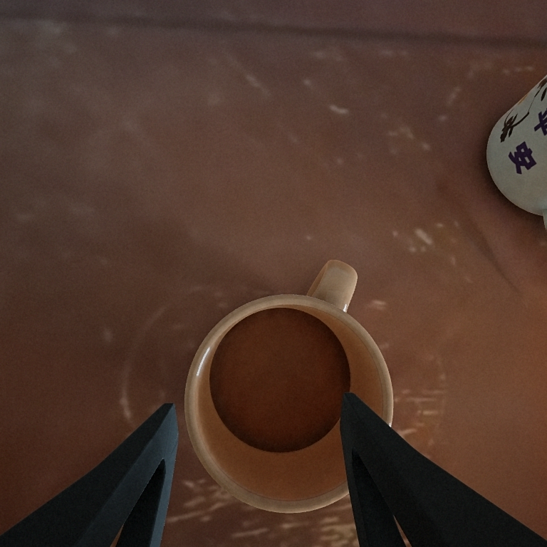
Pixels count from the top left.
**The peach mug located at (308, 352) is how far from the camera (meters)?**
Approximately 0.242 metres.

**Distance between the point at (433, 426) and the peach mug located at (308, 352) please
Answer in meters.**
Approximately 0.094 metres.

**0.1 metres — is the point at (433, 426) closer than that to the camera? True or false?**
False.

**How far is it from the point at (389, 496) over to the point at (186, 81) (meters)?**
Approximately 0.295 metres.

**For the point at (389, 496) and the point at (186, 81), which is farther from the camera?**
The point at (186, 81).

